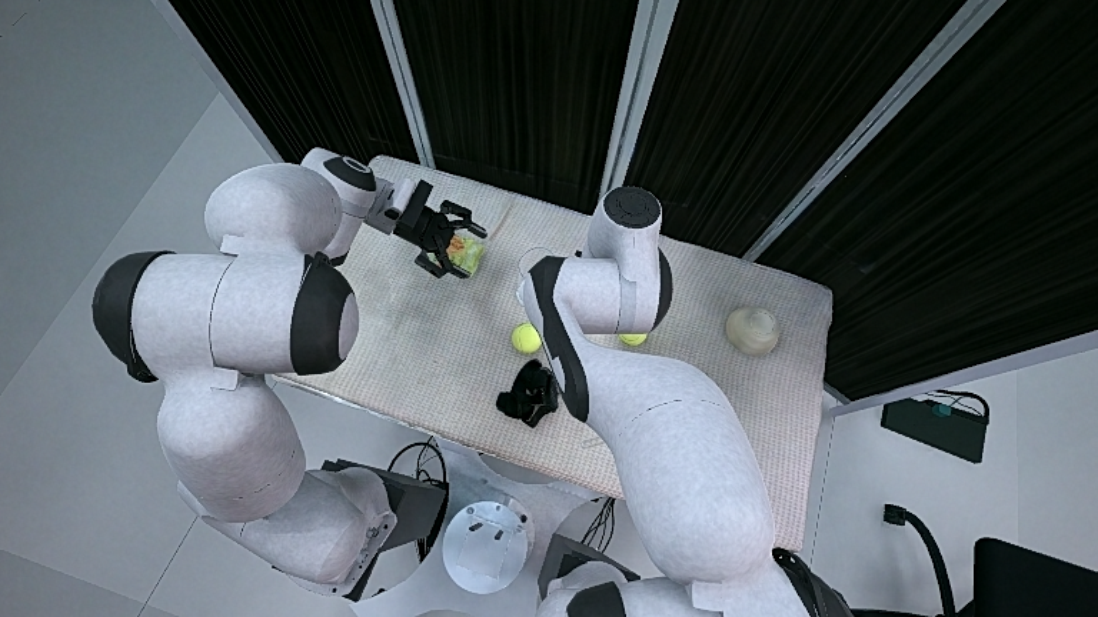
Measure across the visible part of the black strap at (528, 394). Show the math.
Actual span ≈ 10.1 cm
Opposite edges: (514, 381), (549, 412)
Span in pixels = √((549 - 514)² + (412 - 381)²) = 47 px
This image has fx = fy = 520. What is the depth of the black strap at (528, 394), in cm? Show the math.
Depth = focal length · actual span / span in pixels = 520 · 10.1 / 47 = 111.7 cm
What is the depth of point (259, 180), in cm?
49.6
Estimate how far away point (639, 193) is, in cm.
62.9
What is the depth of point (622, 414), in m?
0.433
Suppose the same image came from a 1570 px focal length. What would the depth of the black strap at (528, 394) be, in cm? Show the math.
Depth = focal length · actual span / span in pixels = 1570 · 10.1 / 47 = 337.4 cm
